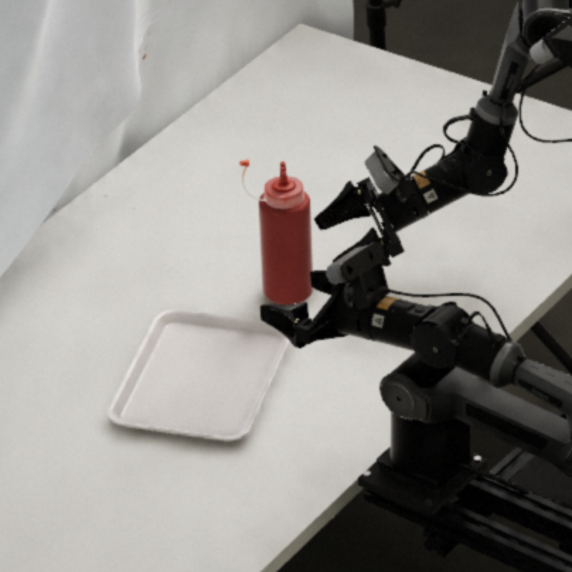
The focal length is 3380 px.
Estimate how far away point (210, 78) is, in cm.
501.8
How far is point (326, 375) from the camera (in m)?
4.418
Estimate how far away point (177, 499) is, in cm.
421.8
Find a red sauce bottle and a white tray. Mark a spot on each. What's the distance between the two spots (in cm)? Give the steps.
Red sauce bottle: at (292, 272), depth ≈ 452.6 cm
White tray: at (189, 370), depth ≈ 444.0 cm
Gap in the image plane ≈ 18.7 cm
Depth gap = 452.6 − 444.0 = 8.6 cm
Total distance = √(gap in the image plane² + depth gap²) = √(18.7² + 8.6²) = 20.6 cm
